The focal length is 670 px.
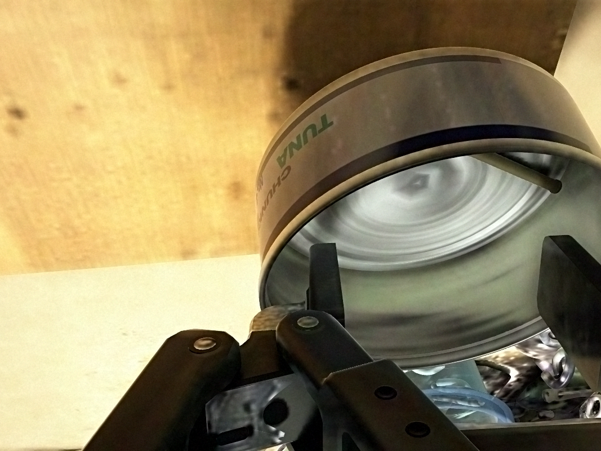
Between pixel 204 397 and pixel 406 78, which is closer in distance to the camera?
pixel 204 397

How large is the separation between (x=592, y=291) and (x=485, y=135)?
0.043 m

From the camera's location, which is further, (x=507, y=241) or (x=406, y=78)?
(x=507, y=241)

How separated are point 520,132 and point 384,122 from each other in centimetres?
2.6

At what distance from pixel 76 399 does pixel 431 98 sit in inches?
11.70

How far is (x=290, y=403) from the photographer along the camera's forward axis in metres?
0.121

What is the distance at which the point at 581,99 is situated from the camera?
0.752ft

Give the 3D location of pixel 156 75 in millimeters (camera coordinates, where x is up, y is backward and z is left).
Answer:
(40, -180, 38)

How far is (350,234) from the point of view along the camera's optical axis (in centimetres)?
18.7

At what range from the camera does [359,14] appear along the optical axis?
0.173m

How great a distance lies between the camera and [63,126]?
0.623ft

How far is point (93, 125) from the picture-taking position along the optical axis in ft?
0.626

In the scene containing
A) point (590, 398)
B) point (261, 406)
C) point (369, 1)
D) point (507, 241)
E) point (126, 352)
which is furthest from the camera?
point (126, 352)

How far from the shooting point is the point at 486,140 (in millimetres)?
120

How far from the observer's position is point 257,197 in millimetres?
159

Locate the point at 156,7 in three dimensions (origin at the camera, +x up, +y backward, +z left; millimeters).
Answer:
(53, -165, 35)

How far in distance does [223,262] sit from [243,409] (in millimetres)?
166
